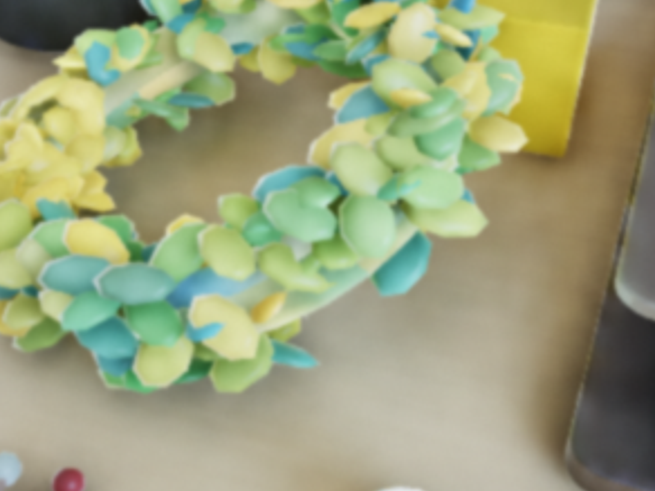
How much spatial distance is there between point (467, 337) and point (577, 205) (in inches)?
2.82

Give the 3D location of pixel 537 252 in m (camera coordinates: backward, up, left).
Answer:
(-0.308, -0.002, -0.073)

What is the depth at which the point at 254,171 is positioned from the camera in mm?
339

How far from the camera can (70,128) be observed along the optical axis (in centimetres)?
31.0

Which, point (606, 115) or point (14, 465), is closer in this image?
point (14, 465)

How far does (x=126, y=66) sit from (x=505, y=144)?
137 mm

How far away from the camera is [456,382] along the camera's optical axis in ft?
0.913

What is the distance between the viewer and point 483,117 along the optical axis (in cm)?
26.3

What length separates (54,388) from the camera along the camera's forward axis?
0.284m

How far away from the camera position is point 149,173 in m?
0.341

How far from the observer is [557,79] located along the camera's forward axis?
1.007 ft

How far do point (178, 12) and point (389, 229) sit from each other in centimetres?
14.3

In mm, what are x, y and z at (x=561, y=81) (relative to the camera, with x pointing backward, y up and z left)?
(-307, 58, -83)

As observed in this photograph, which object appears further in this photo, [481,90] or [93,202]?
[93,202]

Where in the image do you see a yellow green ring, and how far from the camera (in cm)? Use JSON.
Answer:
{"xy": [303, 216], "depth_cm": 23.6}

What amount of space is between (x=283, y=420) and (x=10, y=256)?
0.093 meters

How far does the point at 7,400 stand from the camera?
282mm

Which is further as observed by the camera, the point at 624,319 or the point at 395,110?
the point at 624,319
